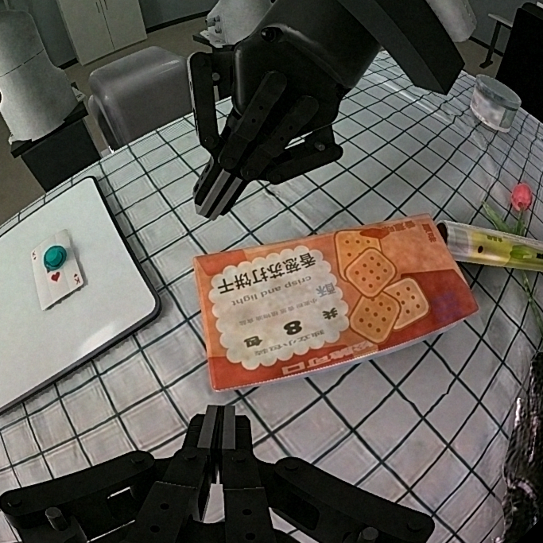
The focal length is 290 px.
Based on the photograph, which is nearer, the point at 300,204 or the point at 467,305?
the point at 467,305

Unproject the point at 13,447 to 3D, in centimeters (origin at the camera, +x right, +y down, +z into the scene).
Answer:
(-22.9, 18.3, 16.0)

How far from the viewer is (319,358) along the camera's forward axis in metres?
0.169

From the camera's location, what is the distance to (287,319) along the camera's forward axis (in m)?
0.181

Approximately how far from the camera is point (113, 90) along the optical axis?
1.320 ft

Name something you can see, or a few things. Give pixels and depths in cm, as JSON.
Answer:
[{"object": "orange cookie box", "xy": [307, 290], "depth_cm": 18.9}, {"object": "pink tulip flower", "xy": [518, 193], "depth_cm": 27.6}, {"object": "clear plastic jar", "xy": [484, 102], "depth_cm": 36.0}, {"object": "black plastic wrapped package", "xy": [534, 369], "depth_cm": 19.0}, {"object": "playing card", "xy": [65, 278], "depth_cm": 23.5}, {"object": "white dry erase board", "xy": [13, 349], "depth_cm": 19.9}]

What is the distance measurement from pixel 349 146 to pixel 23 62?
1.734ft

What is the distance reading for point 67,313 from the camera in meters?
0.222

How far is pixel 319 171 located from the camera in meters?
0.314

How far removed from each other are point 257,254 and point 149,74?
1.574 feet

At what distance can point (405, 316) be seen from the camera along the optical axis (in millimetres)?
180

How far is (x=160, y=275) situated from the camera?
0.827 feet

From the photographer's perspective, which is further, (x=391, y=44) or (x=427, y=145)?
(x=427, y=145)

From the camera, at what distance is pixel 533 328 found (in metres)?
0.221

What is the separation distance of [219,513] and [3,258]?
354 mm

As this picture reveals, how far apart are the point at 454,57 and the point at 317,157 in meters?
0.114

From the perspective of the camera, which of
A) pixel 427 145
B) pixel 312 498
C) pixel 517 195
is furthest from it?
pixel 427 145

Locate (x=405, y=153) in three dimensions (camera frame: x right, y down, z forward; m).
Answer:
(0.182, -0.148, 0.333)
